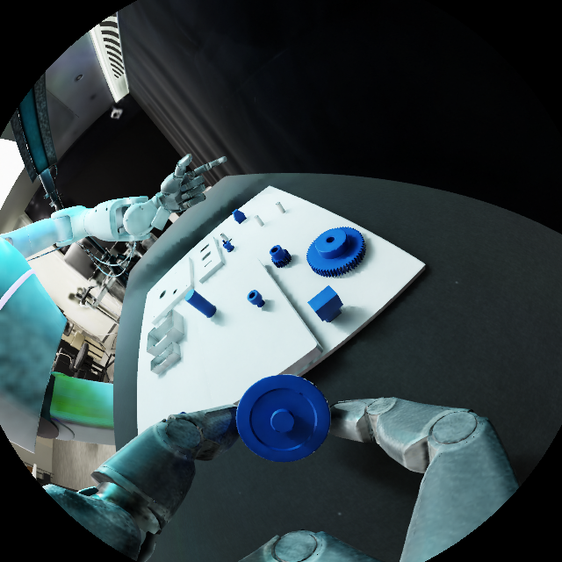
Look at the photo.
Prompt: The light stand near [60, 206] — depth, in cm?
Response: The depth is 51.9 cm.

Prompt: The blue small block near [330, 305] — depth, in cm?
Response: The depth is 15.9 cm.

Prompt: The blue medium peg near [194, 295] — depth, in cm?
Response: The depth is 22.0 cm.

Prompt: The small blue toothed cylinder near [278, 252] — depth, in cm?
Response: The depth is 23.8 cm.

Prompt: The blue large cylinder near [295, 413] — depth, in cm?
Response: The depth is 6.6 cm.

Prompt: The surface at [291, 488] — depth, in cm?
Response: The depth is 10.5 cm.

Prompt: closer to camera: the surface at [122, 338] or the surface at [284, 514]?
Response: The surface at [284, 514] is nearer.

